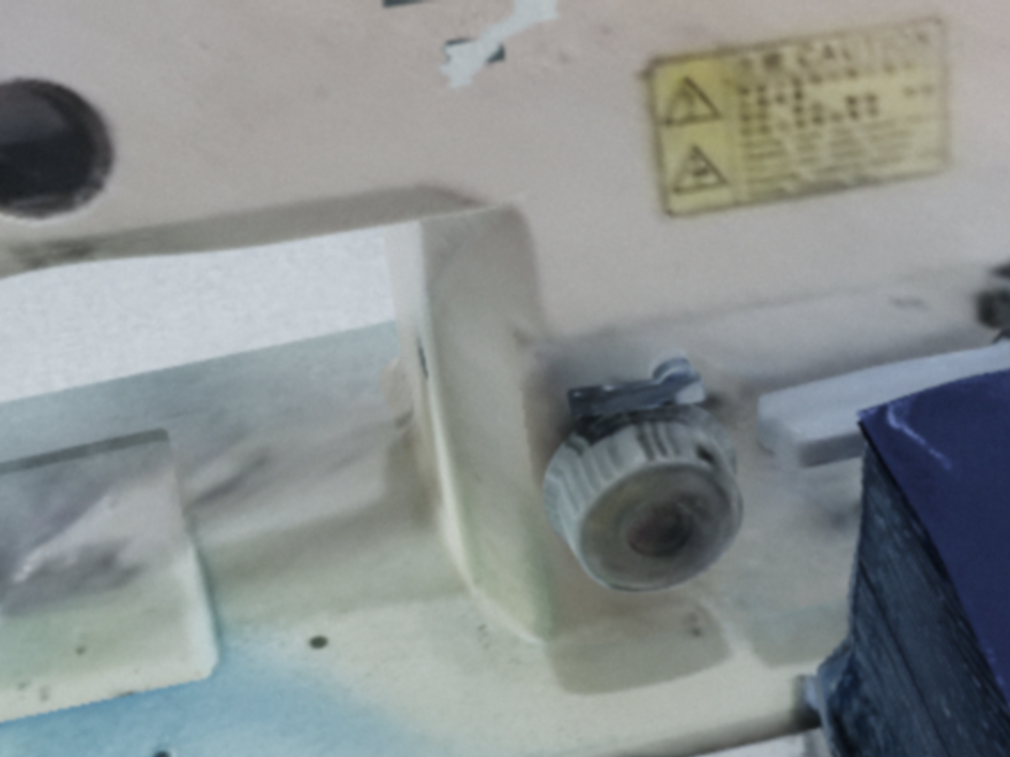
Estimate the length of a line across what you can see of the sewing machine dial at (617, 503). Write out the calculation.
Physical size ≈ 4.4 cm
Edge pixels: (545, 513), (738, 489)
Size in pixels = √((738 - 545)² + (513 - 489)²) = 194 px
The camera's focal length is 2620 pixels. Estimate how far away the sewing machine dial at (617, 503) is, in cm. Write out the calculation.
Distance = focal length · physical size / size in pixels = 2620 · 4.4 / 194 = 59.4 cm
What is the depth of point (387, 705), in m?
0.608
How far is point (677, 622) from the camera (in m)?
0.618
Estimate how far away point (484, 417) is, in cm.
58.7
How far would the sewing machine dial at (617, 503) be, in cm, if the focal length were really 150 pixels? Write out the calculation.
Distance = focal length · physical size / size in pixels = 150 · 4.4 / 194 = 3.4 cm
